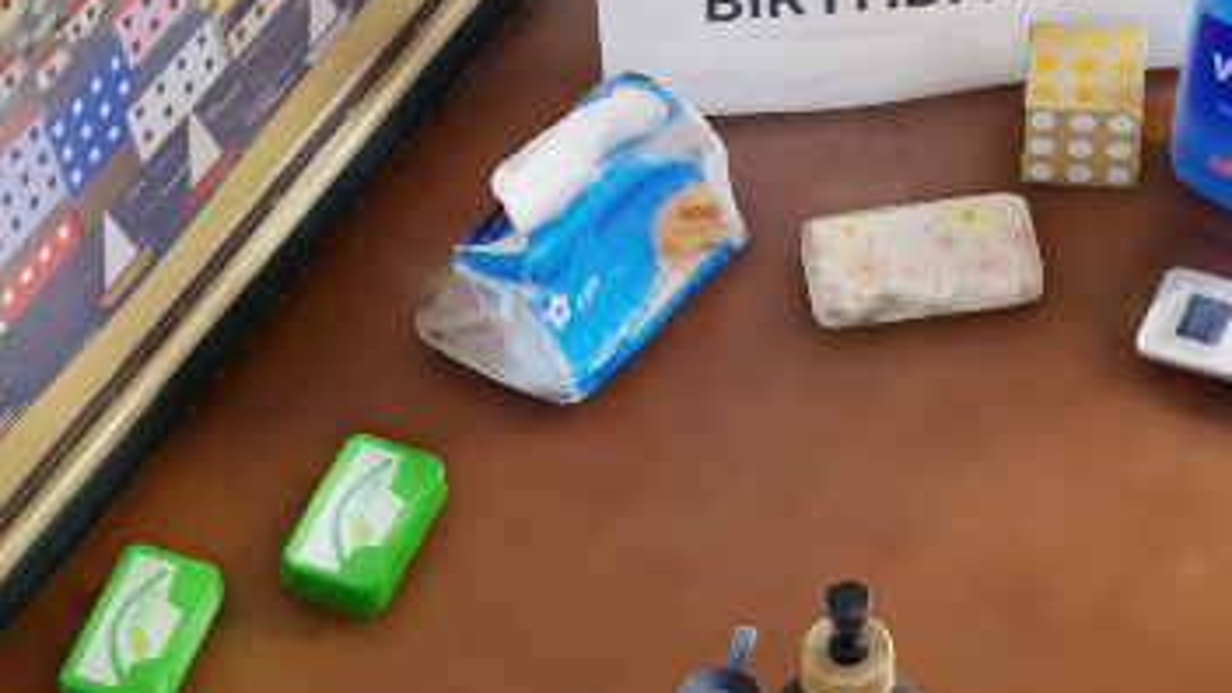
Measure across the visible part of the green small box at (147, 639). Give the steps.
True size ≈ 5.1 cm
Edge pixels: (91, 611), (190, 661)
Size in pixels = √((190 - 91)² + (661 - 611)²) = 111 px
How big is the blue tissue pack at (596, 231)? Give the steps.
True size ≈ 16.0 cm
Edge pixels: (465, 363), (706, 122)
Size in pixels = √((706 - 465)² + (363 - 122)²) = 341 px
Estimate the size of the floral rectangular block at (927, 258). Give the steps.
True size ≈ 10.9 cm
Edge pixels: (805, 275), (1035, 245)
Size in pixels = √((1035 - 805)² + (275 - 245)²) = 232 px
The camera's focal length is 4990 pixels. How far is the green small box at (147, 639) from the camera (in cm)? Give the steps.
Depth = focal length · true size / size in pixels = 4990 · 5.1 / 111 = 229.3 cm
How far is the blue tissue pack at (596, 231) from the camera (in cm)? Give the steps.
Depth = focal length · true size / size in pixels = 4990 · 16.0 / 341 = 234.1 cm
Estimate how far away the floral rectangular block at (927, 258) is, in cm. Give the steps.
Depth = focal length · true size / size in pixels = 4990 · 10.9 / 232 = 234.4 cm
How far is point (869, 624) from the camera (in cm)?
204.8
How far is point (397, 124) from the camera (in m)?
2.440
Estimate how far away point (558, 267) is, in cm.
230.8
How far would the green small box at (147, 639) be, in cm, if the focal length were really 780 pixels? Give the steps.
Depth = focal length · true size / size in pixels = 780 · 5.1 / 111 = 35.8 cm
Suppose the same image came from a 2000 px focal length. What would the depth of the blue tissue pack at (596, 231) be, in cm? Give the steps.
Depth = focal length · true size / size in pixels = 2000 · 16.0 / 341 = 93.8 cm
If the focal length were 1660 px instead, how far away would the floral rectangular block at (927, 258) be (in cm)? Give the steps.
Depth = focal length · true size / size in pixels = 1660 · 10.9 / 232 = 78.0 cm
